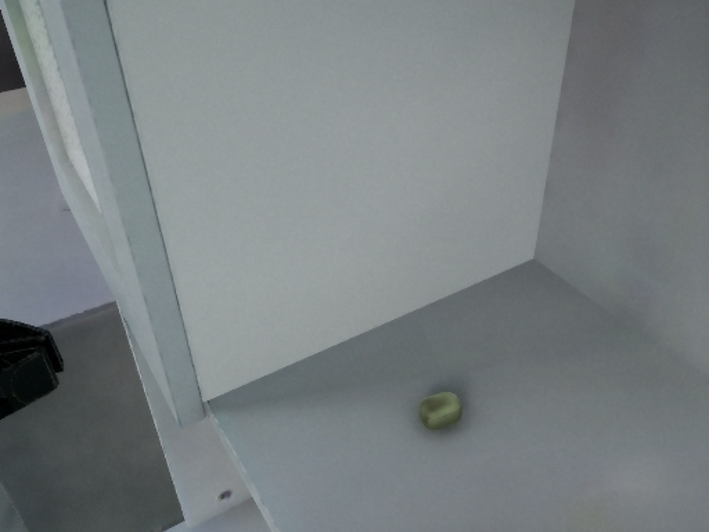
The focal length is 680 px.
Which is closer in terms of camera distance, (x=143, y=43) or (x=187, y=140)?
(x=143, y=43)

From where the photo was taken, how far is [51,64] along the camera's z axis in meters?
0.407

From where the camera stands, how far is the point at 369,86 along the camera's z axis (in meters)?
0.331

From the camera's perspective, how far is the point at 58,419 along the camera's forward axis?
141.1 centimetres

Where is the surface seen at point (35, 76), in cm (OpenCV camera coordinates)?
(-22.3, -13.2, 47.7)

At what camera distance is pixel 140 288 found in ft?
1.069

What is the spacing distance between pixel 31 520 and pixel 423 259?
4.754 feet

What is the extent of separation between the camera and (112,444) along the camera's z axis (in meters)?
1.521

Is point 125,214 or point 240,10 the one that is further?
point 125,214

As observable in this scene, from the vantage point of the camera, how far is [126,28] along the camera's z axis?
259 mm

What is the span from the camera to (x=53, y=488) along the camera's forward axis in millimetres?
1499

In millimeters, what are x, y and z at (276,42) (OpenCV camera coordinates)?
(-34, -96, 293)

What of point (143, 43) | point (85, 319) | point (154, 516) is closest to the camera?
point (143, 43)

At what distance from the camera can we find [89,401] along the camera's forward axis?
4.682ft

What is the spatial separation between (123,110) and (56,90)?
0.196m

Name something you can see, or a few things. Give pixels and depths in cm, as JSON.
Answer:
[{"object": "small olive-green cylinder", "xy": [442, 408], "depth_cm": 35.7}, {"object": "white cabinet door", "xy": [75, 35], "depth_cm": 25.1}]

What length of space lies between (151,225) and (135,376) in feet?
4.048

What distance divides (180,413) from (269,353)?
0.191 feet
